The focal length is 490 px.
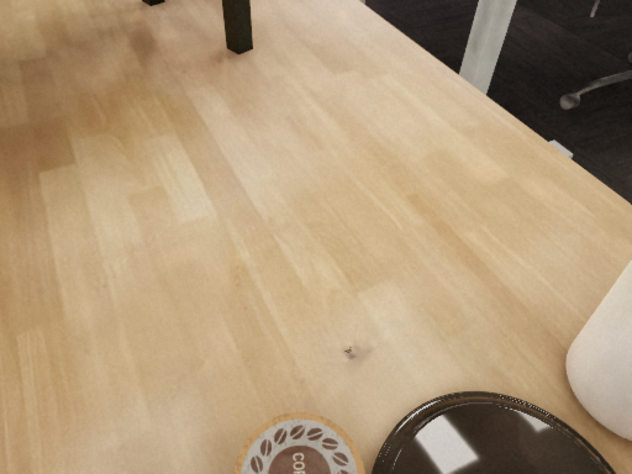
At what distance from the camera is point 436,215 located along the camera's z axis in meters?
0.352

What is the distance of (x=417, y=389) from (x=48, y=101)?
39.7 centimetres

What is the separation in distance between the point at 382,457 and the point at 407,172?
22.4cm

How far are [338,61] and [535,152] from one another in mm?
218

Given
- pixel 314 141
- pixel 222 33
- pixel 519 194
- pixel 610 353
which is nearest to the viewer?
pixel 610 353

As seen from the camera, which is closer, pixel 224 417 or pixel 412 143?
pixel 224 417

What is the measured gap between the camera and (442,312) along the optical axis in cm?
29.4

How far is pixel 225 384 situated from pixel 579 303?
0.221m

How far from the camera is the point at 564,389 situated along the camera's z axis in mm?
263

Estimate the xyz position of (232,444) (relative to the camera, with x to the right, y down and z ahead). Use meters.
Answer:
(-0.041, 0.102, 0.237)

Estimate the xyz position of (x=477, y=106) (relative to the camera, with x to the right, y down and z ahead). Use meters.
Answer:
(0.151, -0.122, 0.454)

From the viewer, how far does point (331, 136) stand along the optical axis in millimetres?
414

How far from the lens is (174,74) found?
474 millimetres

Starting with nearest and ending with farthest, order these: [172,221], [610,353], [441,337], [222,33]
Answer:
1. [610,353]
2. [441,337]
3. [172,221]
4. [222,33]

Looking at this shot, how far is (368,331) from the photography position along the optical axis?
0.931 feet

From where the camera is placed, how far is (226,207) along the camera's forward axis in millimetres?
350

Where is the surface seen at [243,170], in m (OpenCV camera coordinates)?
(-0.056, -0.051, 0.378)

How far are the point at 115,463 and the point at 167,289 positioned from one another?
10.2cm

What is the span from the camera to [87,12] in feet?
1.839

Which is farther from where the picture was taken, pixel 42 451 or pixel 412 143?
pixel 412 143

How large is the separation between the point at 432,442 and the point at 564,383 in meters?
0.090

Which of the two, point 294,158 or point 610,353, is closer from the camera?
point 610,353

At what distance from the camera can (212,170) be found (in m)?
0.377
